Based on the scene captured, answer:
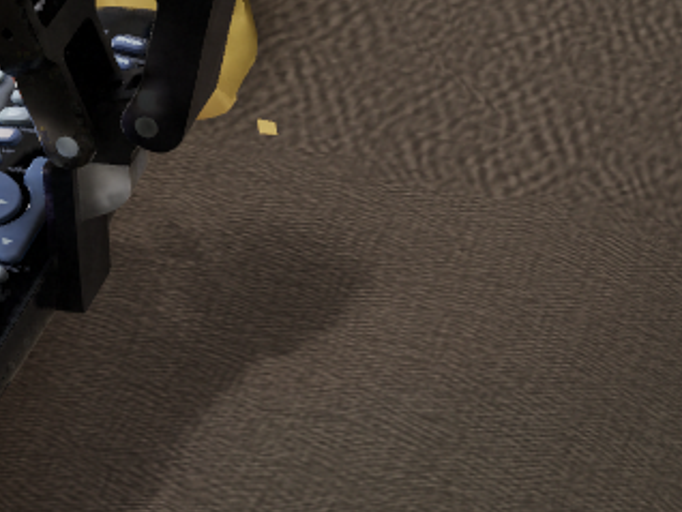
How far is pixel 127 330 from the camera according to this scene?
60.09 inches

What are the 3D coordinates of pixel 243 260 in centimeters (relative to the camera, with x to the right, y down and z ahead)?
(-3.4, 0.2, 156.2)

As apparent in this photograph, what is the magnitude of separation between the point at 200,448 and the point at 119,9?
1.396ft

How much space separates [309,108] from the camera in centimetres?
164.8

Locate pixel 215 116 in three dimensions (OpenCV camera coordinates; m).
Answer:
(-0.046, -0.051, 1.641)

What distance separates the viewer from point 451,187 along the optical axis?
5.270 feet

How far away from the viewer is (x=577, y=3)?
1713mm

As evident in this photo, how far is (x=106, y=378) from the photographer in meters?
1.504

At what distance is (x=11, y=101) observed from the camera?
1.028 m

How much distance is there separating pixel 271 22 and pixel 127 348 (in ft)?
0.717

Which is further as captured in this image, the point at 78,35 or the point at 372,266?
the point at 372,266

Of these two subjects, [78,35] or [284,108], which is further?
[284,108]

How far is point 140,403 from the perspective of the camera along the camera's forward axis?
4.896 ft

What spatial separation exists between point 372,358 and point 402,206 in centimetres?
9.8

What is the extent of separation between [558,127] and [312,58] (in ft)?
0.329

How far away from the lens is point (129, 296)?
154.3 cm

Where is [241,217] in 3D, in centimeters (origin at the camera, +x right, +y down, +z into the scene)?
(-3.5, -1.4, 158.6)

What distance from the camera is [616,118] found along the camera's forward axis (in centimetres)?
164.8

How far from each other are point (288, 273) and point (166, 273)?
4.2 centimetres

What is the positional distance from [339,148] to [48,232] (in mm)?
655

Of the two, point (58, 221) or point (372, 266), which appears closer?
point (58, 221)
